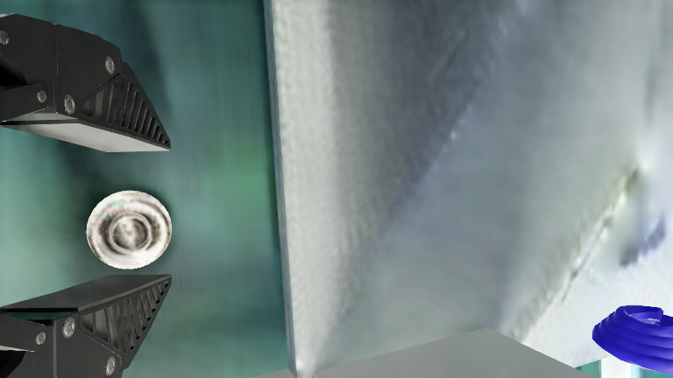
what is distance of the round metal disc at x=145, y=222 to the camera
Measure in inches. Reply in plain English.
In camera coordinates, the round metal disc at x=145, y=222 has a depth of 8.5 inches.
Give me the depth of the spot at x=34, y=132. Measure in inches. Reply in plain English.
The image puts the spot at x=34, y=132 at a depth of 5.9 inches.
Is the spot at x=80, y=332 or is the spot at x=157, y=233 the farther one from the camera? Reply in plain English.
In this photo, of the spot at x=80, y=332 and the spot at x=157, y=233, the more distant one is the spot at x=157, y=233.
